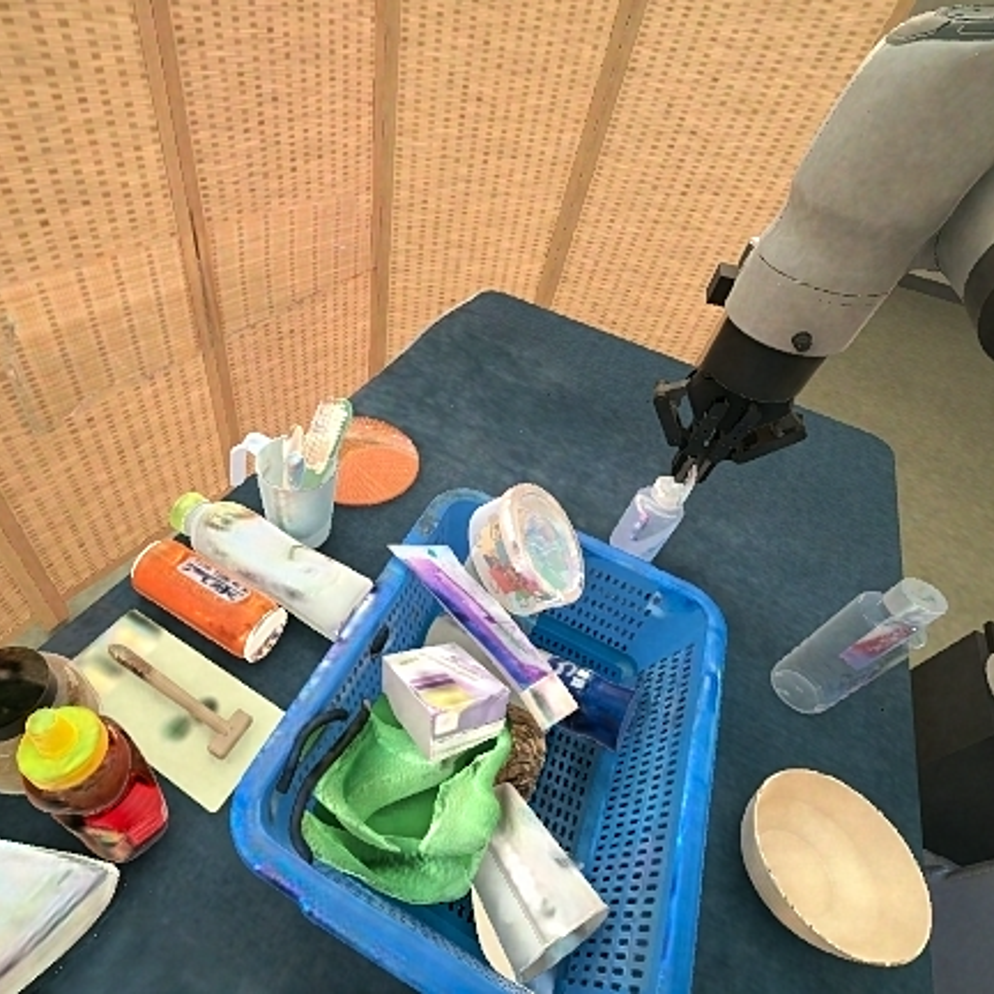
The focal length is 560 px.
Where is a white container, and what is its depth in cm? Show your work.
Location: (537, 880)
Opposite edges: (483, 908), (560, 847)
Size in pixels = sqrt((560 - 483)^2 + (908 - 847)^2) = 98 px
True size: about 6.2 cm
Depth = focal length * true size / size in pixels = 560 * 6.2 / 98 = 35.4 cm
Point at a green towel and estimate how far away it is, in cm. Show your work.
Location: (438, 829)
Opposite edges: (324, 757), (496, 821)
Size in pixels = sqrt((496 - 324)^2 + (821 - 757)^2) = 184 px
True size: about 11.4 cm
Depth = focal length * true size / size in pixels = 560 * 11.4 / 184 = 34.7 cm
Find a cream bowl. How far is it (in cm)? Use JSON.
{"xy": [845, 903], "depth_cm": 42.0}
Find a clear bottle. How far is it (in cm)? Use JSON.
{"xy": [817, 666], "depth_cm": 49.8}
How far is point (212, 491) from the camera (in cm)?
146.9
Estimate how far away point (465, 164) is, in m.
1.33
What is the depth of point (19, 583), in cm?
112.6
